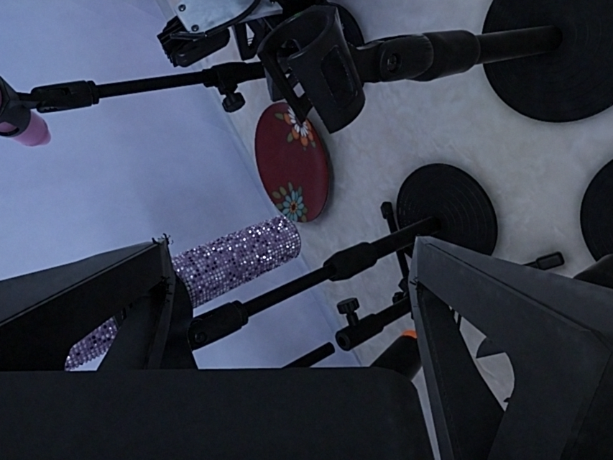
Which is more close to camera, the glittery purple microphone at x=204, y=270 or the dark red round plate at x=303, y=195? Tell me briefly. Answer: The glittery purple microphone, by the look of it.
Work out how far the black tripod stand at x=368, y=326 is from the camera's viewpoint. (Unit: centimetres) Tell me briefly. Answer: About 40.4 cm.
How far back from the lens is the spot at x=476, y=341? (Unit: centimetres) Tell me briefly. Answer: Somewhere near 49.4 cm.
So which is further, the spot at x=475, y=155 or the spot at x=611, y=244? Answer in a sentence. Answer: My answer is the spot at x=475, y=155.
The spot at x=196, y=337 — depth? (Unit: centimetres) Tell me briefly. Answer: About 31.8 cm.
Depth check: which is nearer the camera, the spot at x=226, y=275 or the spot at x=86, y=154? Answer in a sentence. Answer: I'd say the spot at x=226, y=275.
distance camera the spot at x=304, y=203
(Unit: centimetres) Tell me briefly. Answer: 64.7 cm, roughly.
